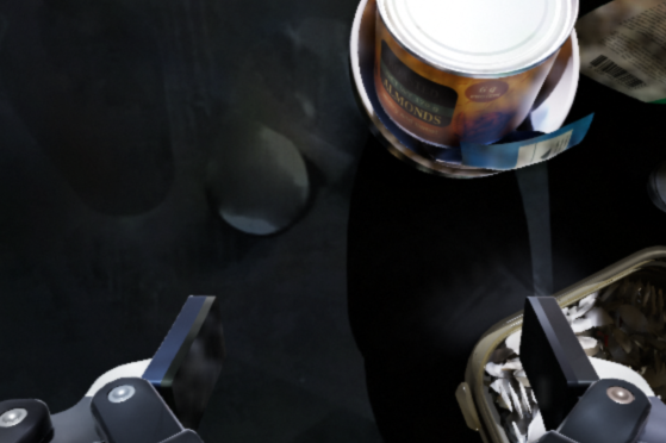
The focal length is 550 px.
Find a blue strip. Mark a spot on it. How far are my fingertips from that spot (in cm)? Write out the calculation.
Where the fingertips would meet: pixel (372, 300), depth ≈ 16.8 cm
Blue strip: pixel (487, 155), depth ≈ 25.0 cm
Forward = object depth - fingertip depth = 25.0 - 16.8 = 8.2 cm
Right of the fingertips ≈ 5.2 cm
Down from the fingertips ≈ -5.6 cm
Straight-line distance = sqrt(forward^2 + right^2 + down^2) = sqrt(8.2^2 + 5.2^2 + (-5.6)^2) = 11.2 cm
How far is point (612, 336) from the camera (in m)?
0.293
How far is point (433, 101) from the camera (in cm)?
24.2
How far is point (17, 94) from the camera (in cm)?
28.6
